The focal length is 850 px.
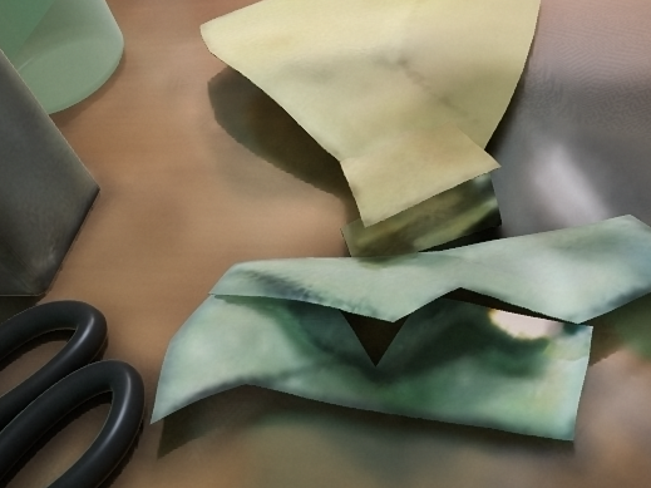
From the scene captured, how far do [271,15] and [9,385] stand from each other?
0.168 m

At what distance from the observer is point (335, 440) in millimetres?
230

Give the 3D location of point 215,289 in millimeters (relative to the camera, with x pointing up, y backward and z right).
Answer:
(-14, -261, -33)

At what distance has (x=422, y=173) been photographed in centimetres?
26.2

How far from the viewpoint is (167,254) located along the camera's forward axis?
0.298 meters

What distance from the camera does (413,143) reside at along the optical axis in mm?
278

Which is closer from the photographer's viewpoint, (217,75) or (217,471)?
(217,471)

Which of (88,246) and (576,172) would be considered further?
(88,246)

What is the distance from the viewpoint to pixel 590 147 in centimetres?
27.2

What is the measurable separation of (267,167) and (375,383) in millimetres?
109

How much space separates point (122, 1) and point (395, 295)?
259mm

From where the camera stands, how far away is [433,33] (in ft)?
1.036

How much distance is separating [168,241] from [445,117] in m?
0.105

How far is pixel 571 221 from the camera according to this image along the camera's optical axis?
0.255 metres

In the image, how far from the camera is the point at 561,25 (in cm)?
31.6

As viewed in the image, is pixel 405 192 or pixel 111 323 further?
pixel 111 323

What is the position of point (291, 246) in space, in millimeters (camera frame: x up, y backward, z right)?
(-1, -283, -11)
